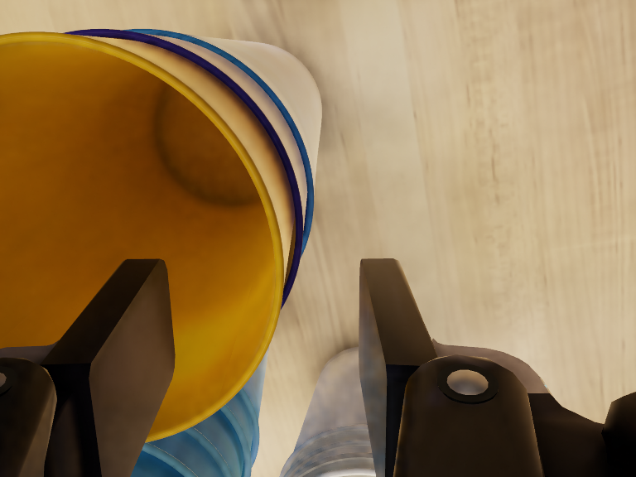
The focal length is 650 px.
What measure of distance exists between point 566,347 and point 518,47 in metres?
0.16

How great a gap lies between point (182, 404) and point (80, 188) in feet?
0.32

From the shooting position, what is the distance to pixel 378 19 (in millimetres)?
305

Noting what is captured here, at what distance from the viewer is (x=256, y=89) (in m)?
0.16

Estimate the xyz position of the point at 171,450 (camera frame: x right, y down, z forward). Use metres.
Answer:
(-0.044, 0.063, 0.193)

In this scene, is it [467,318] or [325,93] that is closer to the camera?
[325,93]

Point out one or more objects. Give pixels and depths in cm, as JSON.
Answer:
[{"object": "cup", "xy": [343, 454], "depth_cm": 25.6}, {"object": "violet tumbler", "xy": [299, 182], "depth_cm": 15.5}]

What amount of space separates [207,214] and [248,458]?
0.10m

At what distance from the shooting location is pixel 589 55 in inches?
11.87

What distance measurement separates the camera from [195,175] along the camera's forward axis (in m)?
0.28

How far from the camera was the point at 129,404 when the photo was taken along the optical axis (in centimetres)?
8.8

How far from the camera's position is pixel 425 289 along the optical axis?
1.140 ft

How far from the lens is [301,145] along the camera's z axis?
17.3 cm

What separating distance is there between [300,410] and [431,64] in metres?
0.21

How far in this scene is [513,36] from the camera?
302 millimetres

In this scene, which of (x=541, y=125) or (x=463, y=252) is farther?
(x=463, y=252)

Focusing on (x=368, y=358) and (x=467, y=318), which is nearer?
(x=368, y=358)

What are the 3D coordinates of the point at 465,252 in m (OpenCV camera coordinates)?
(0.077, 0.008, 0.339)
